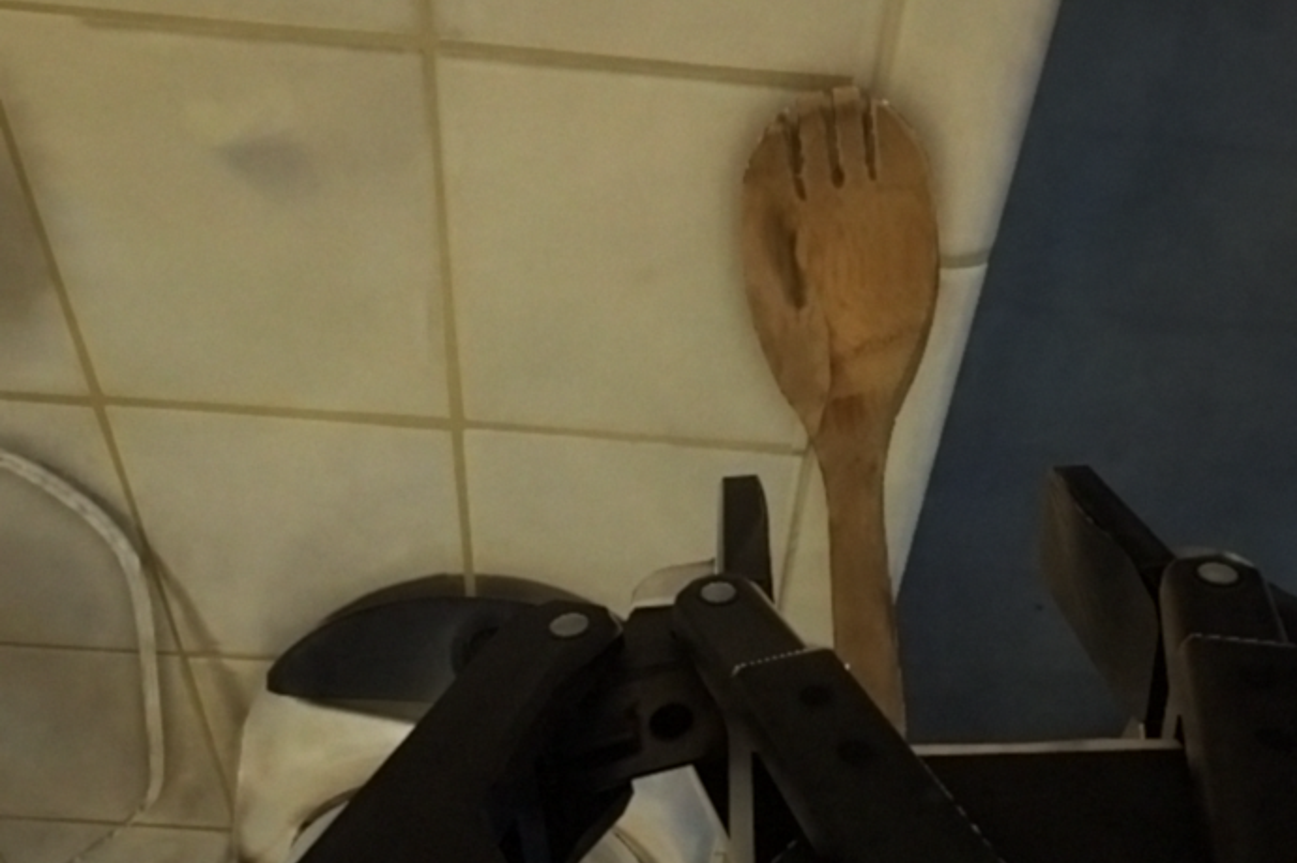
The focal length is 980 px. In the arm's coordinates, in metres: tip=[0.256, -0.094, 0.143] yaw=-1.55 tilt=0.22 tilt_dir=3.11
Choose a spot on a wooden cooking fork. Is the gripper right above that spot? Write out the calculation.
Wooden cooking fork: at (824, 265)
Where the gripper would land: (833, 244)
Gap right in the picture ≈ -0.002 m
Gap up in the picture ≈ -0.007 m
Picture right, in the arm's axes = (cos(yaw), sin(yaw)) = (cos(-1.55), sin(-1.55)) = (0.021, -1.000)
Picture up, in the arm's axes = (-sin(yaw), cos(yaw)) = (1.000, 0.021)
Move = gap right · picture right + gap up · picture up = -0.002 · (0.021, -1.000) + (-0.007) · (1.000, 0.021) = (-0.007, 0.002) m
Target = tip + move = (0.256, -0.094) + (-0.007, 0.002) = (0.249, -0.092) m
Length of the move = √((-0.007)² + 0.002²) = 0.007 m
Lined up (within 0.02 m)? 0.007 < 0.02, so yes
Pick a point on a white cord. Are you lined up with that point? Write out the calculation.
White cord: at (19, 462)
Where the gripper would land: (833, 244)
Gap right in the picture ≈ -0.251 m
Gap up in the picture ≈ -0.061 m
Picture right, in the arm's axes = (cos(yaw), sin(yaw)) = (cos(-1.55), sin(-1.55)) = (0.021, -1.000)
Picture up, in the arm's axes = (-sin(yaw), cos(yaw)) = (1.000, 0.021)
Move = gap right · picture right + gap up · picture up = -0.251 · (0.021, -1.000) + (-0.061) · (1.000, 0.021) = (-0.066, 0.250) m
Target = tip + move = (0.256, -0.094) + (-0.066, 0.250) = (0.190, 0.156) m
Length of the move = √((-0.066)² + 0.250²) = 0.259 m
Lined up (within 0.02 m)? 0.259 ≥ 0.02, so no
